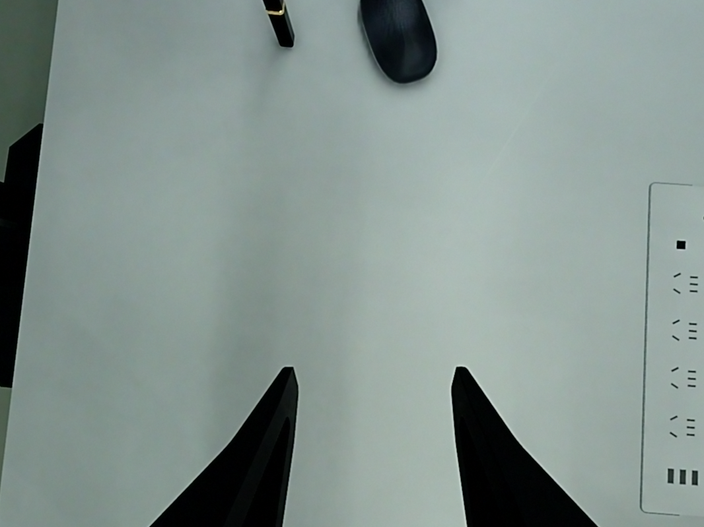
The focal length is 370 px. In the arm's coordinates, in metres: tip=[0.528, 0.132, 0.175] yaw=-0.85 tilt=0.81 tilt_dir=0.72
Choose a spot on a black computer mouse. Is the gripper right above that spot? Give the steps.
Black computer mouse: at (397, 0)
Spot straight below the gripper: (377, 335)
Gap right in the picture ≈ 0.019 m
Gap up in the picture ≈ 0.297 m
Picture right, in the arm's axes = (cos(yaw), sin(yaw)) = (cos(-0.85), sin(-0.85)) = (0.660, -0.751)
Picture up, in the arm's axes = (-sin(yaw), cos(yaw)) = (0.751, 0.660)
Move = gap right × picture right + gap up × picture up = 0.019 × (0.660, -0.751) + 0.297 × (0.751, 0.660) = (0.236, 0.182) m
New position = tip + move = (0.528, 0.132) + (0.236, 0.182) = (0.764, 0.314) m
Distance to move = √(0.236² + 0.182²) = 0.298 m
Lined up (within 0.02 m)? 0.298 ≥ 0.02, so no
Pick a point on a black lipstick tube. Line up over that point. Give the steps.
Black lipstick tube: at (273, 3)
Spot straight below the gripper: (377, 335)
Gap right in the picture ≈ -0.083 m
Gap up in the picture ≈ 0.272 m
Picture right, in the arm's axes = (cos(yaw), sin(yaw)) = (cos(-0.85), sin(-0.85)) = (0.660, -0.751)
Picture up, in the arm's axes = (-sin(yaw), cos(yaw)) = (0.751, 0.660)
Move = gap right × picture right + gap up × picture up = -0.083 × (0.660, -0.751) + 0.272 × (0.751, 0.660) = (0.149, 0.242) m
New position = tip + move = (0.528, 0.132) + (0.149, 0.242) = (0.677, 0.374) m
Distance to move = √(0.149² + 0.242²) = 0.284 m
Lined up before moving (within 0.02 m)? 0.284 ≥ 0.02, so no
